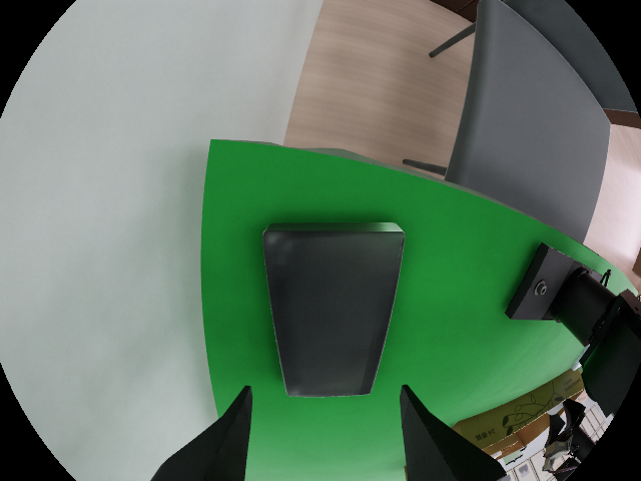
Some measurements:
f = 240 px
The width of the black rectangular slab is 0.077 m.
The range from the camera to the black rectangular slab is 0.134 m.
